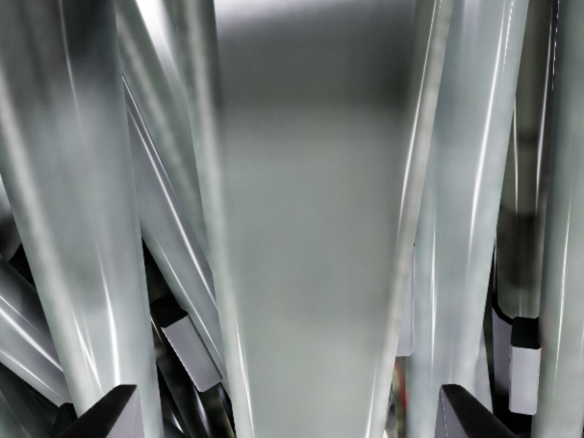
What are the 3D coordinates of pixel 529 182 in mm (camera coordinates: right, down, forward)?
(70, -11, 236)

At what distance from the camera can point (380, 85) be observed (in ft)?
0.263

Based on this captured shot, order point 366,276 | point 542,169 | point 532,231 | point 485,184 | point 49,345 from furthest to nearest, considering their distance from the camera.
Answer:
point 532,231
point 542,169
point 49,345
point 485,184
point 366,276

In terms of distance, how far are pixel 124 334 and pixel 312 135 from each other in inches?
2.52

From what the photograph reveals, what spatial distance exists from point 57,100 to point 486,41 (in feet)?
0.193

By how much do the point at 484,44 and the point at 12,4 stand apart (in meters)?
0.064

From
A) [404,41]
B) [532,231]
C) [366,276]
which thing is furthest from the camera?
[532,231]

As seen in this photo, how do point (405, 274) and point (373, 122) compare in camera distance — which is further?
point (405, 274)

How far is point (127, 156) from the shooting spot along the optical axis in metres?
0.107

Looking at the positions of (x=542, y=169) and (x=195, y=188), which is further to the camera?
(x=542, y=169)

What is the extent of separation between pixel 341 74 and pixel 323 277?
3.4 centimetres

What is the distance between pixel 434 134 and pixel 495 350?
0.744 feet

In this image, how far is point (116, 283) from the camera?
0.122 meters

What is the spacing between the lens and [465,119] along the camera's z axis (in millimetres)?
122

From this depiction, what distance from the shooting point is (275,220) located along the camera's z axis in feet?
0.315

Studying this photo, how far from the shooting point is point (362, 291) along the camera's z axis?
108 millimetres

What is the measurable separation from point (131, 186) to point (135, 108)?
6.8 centimetres

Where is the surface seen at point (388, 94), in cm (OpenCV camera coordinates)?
(1.0, -1.3, 8.1)

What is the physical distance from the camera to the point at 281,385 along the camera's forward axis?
12.7 cm

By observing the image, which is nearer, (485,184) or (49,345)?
(485,184)

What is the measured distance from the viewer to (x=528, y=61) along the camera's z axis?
19.8 centimetres

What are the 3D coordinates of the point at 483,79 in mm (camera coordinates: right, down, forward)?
(28, -20, 116)

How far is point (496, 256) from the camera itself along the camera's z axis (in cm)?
28.5
